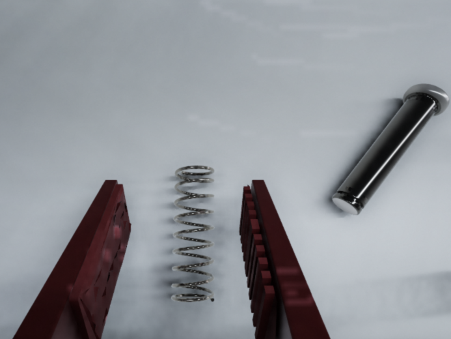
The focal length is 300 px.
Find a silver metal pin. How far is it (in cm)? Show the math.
Position in the image: (377, 171)
Edges: (337, 206), (437, 86)
Size in pixels = √((437 - 337)² + (206 - 86)²) = 156 px
Physical size ≈ 6.1 cm
Distance = focal length · physical size / size in pixels = 300 · 6.1 / 156 = 11.7 cm
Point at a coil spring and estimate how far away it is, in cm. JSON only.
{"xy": [186, 266], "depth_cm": 10.5}
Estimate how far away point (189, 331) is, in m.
0.116
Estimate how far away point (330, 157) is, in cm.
12.9
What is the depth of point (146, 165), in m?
0.128
